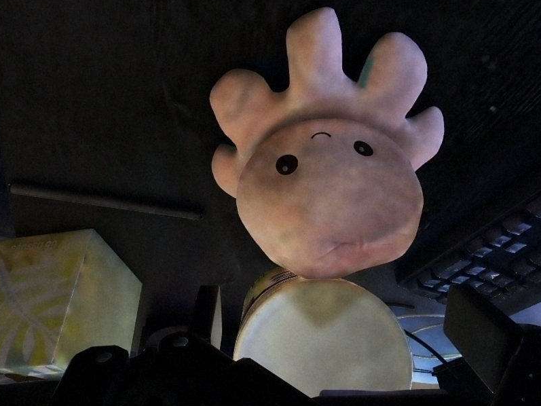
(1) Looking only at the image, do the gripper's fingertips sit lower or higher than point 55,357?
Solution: Higher
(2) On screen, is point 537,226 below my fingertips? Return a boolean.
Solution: False
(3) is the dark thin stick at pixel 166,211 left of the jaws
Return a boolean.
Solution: True
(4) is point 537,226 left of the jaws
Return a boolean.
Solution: False
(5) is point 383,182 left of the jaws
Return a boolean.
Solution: False
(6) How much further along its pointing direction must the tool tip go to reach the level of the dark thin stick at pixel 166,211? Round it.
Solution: 19cm
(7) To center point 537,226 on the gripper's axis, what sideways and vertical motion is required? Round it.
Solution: 22cm right / 3cm down
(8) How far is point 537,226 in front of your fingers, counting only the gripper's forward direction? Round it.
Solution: 18cm
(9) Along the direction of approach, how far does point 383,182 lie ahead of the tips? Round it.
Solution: 6cm
